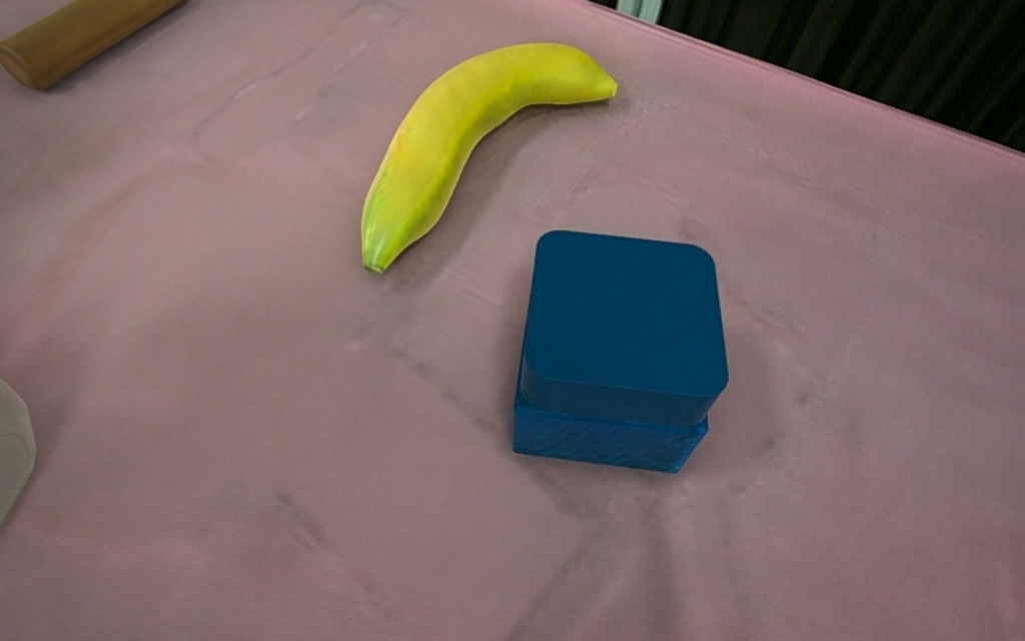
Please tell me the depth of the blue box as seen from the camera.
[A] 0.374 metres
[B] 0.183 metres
[B] 0.183 metres
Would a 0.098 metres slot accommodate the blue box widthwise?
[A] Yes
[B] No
[A] Yes
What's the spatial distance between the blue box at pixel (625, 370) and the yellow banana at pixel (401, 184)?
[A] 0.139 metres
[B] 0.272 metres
[A] 0.139 metres
